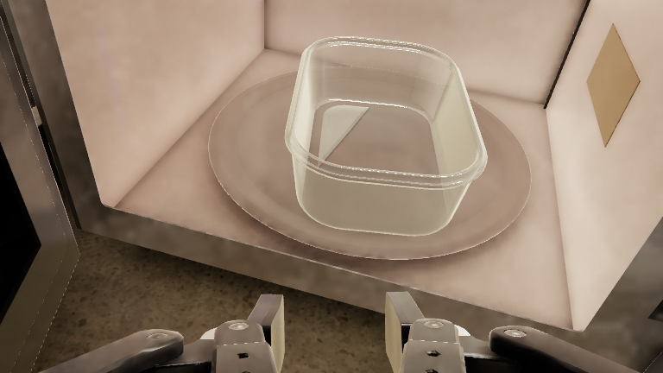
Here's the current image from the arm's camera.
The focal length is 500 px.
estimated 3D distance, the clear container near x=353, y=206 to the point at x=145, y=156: 171 mm
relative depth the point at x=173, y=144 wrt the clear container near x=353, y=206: 99 mm
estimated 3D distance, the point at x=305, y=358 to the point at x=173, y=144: 208 mm
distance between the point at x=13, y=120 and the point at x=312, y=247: 187 mm
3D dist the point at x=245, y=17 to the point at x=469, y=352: 451 mm
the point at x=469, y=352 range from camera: 121 mm
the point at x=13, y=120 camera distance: 250 mm
